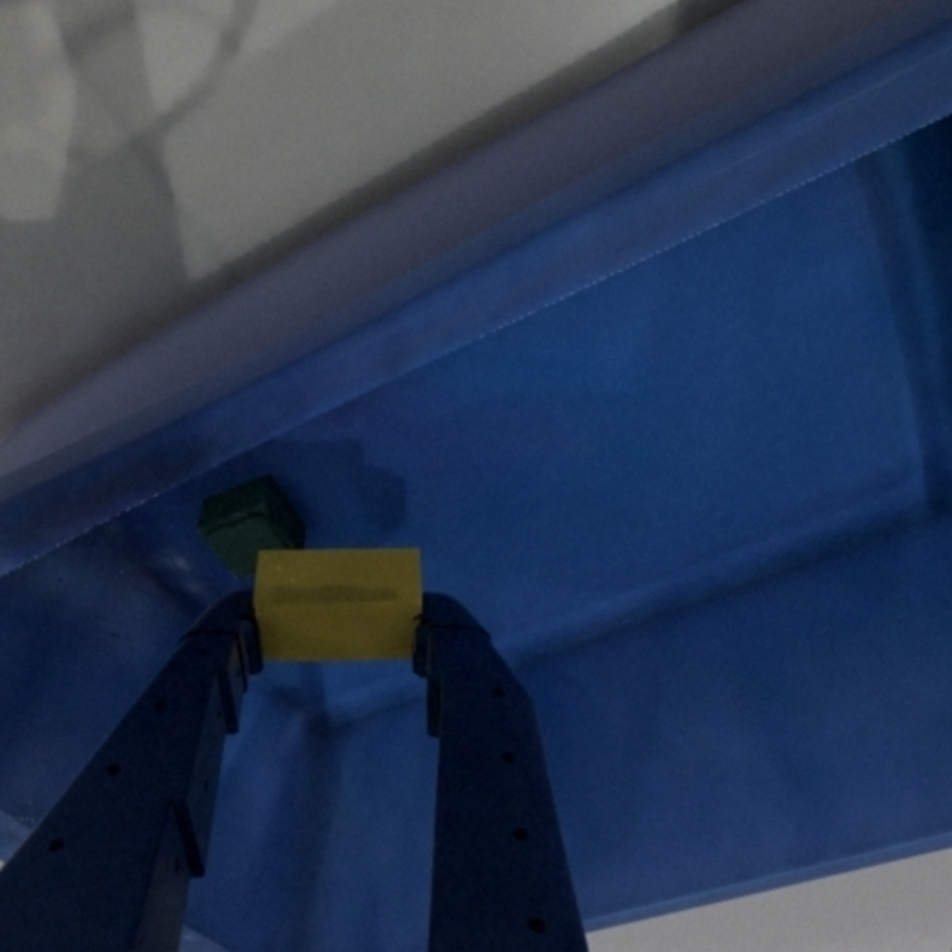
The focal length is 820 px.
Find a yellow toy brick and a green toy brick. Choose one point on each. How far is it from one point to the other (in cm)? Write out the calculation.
Yellow toy brick: at (340, 581), depth ≈ 11.8 cm
Green toy brick: at (248, 527), depth ≈ 16.1 cm
Gap in the image plane ≈ 2.1 cm
Depth gap = 16.1 - 11.8 = 4.3 cm
Straight-line distance = sqrt(gap in the image plane^2 + depth gap^2) = sqrt(2.1^2 + 4.3^2) = 4.8 cm
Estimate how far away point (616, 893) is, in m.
0.154
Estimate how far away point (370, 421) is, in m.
0.160
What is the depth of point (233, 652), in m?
0.112
